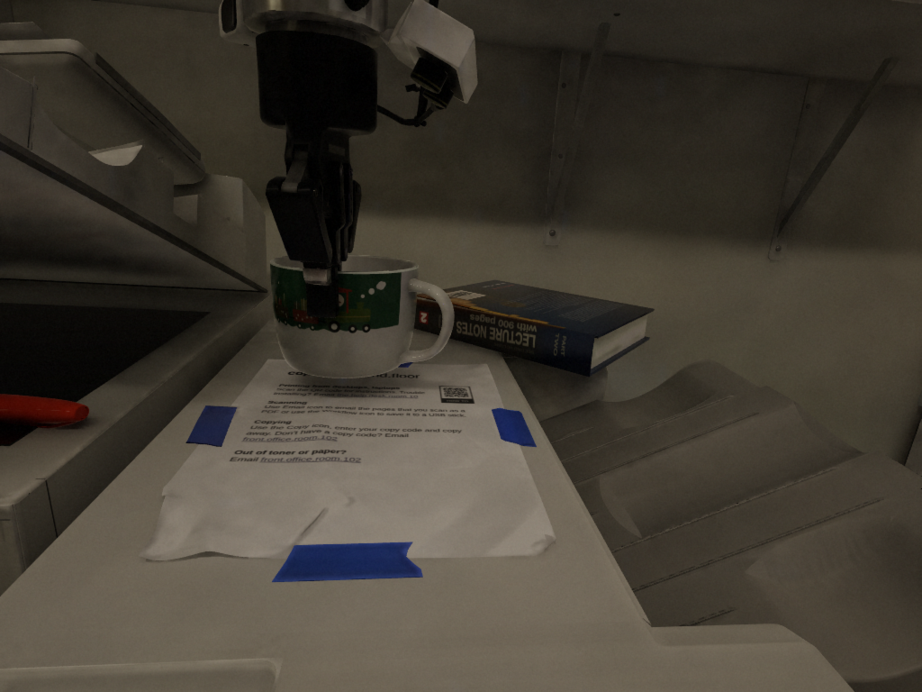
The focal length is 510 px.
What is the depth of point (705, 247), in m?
0.893
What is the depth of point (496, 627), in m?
0.214
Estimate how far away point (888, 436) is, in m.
1.052
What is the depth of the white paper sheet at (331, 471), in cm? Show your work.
True size ≈ 21.7 cm
Edges: (180, 468), (531, 476)
Size in the image = sqrt((531 - 180)^2 + (476 - 468)^2) = 351 px
Distance = focal length * true size / size in the image = 510 * 21.7 / 351 = 31.5 cm
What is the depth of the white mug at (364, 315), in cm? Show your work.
True size ≈ 14.0 cm
Edges: (273, 318), (453, 313)
Size in the image = sqrt((453 - 273)^2 + (318 - 313)^2) = 180 px
Distance = focal length * true size / size in the image = 510 * 14.0 / 180 = 39.7 cm
